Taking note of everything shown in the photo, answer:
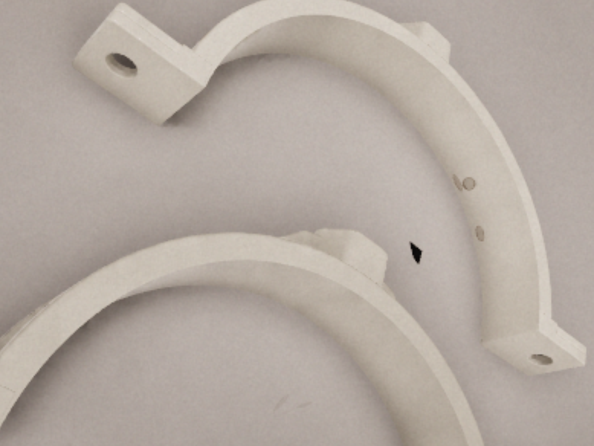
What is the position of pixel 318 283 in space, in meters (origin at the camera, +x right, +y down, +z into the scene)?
(0.005, 0.013, 0.156)

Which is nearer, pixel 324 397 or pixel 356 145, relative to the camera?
pixel 324 397

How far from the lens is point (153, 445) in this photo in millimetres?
142

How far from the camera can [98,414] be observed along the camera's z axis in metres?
0.138

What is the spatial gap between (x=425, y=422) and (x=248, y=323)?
47 mm

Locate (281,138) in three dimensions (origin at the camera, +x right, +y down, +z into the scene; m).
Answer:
(-0.004, -0.021, 0.184)

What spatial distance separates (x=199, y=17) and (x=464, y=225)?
9.5 centimetres

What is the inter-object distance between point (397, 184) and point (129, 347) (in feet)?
0.297

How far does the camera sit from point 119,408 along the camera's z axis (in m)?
0.141

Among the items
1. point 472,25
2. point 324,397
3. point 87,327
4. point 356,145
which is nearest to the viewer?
point 87,327

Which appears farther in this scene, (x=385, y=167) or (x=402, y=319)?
(x=385, y=167)

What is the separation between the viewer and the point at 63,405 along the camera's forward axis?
0.135m

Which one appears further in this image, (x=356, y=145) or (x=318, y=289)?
(x=356, y=145)

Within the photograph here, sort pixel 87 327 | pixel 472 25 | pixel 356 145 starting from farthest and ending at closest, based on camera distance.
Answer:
pixel 472 25, pixel 356 145, pixel 87 327

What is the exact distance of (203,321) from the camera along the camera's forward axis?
0.513 ft

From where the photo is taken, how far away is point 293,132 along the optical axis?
187 mm

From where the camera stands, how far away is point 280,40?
0.184 metres

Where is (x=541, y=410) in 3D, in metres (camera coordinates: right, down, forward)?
(0.071, 0.054, 0.212)

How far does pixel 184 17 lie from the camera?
0.177m

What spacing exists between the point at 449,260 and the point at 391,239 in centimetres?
2.2

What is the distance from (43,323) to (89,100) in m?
0.056

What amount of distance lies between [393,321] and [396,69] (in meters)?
0.075

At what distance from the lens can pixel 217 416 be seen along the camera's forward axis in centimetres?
15.2
